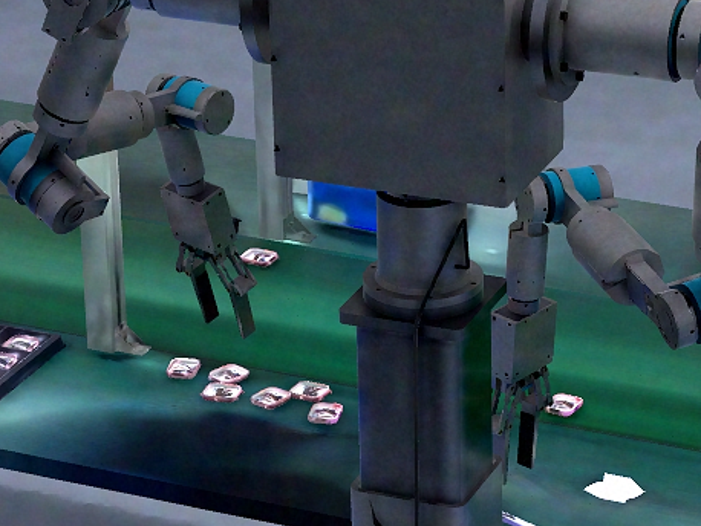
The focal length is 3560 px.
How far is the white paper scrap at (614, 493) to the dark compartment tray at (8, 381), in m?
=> 0.84 m.
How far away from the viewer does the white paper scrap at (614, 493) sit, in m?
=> 4.38 m.
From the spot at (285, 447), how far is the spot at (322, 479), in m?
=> 0.10 m.
